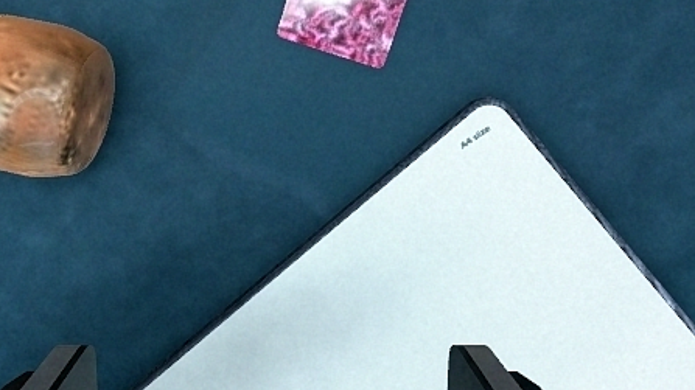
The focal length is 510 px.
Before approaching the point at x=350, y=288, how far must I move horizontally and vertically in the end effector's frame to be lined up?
Right by 3.9cm, then down by 4.5cm
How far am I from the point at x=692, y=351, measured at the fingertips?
27.5cm
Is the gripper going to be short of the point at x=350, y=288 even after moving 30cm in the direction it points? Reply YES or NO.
NO
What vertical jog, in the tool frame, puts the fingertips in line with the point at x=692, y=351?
Down by 8.0cm
